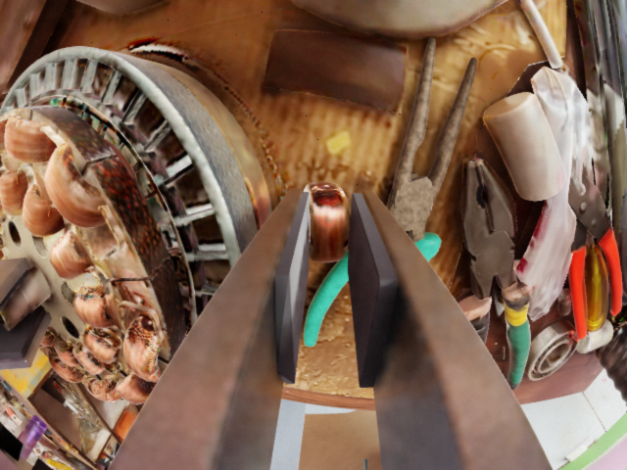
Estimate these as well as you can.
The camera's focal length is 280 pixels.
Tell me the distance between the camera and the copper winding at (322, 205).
9 centimeters

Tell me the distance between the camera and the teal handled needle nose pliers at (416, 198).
11 centimeters

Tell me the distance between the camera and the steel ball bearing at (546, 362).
16 centimeters

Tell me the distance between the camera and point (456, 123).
10 centimeters

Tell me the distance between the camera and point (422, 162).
11 centimeters

